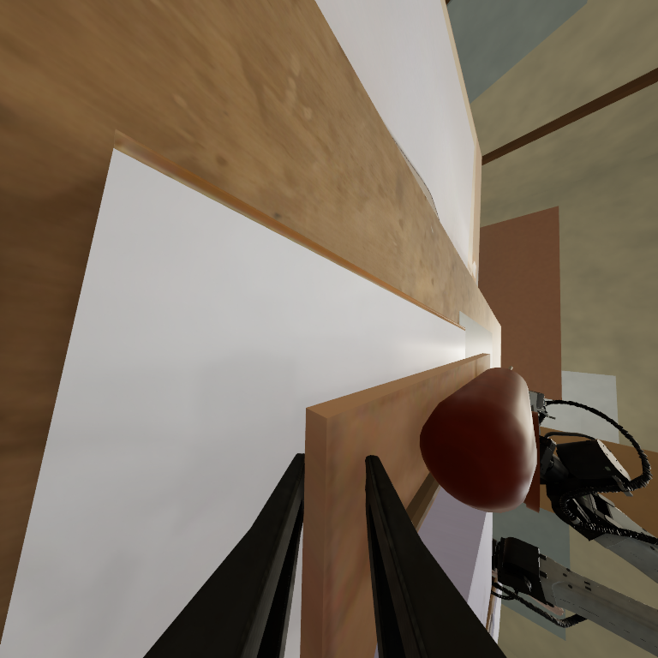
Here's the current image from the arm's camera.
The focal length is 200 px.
Given the spot at pixel [376, 465] and the red handled screwdriver at pixel [479, 421], return the one closer to the camera.

Looks like the spot at pixel [376, 465].

What depth would a depth sensor at the camera report for the spot at pixel [268, 309]?

The spot at pixel [268, 309] sits about 0.113 meters away.

Is the camera closer to the spot at pixel [395, 307] than to the spot at pixel [559, 594]?

Yes.

Give me the range from the camera to the spot at pixel [210, 318].

That's 0.092 meters.

What is the depth value of the spot at pixel [314, 438]?

It's 0.075 meters away.

the depth at the spot at pixel [485, 490]?

About 0.088 meters from the camera.

I'd like to know the distance between the red handled screwdriver at pixel [479, 421] and the spot at pixel [485, 490].

approx 0.029 meters

The spot at pixel [395, 307] from the spot at pixel [376, 465], distance?

0.170 meters

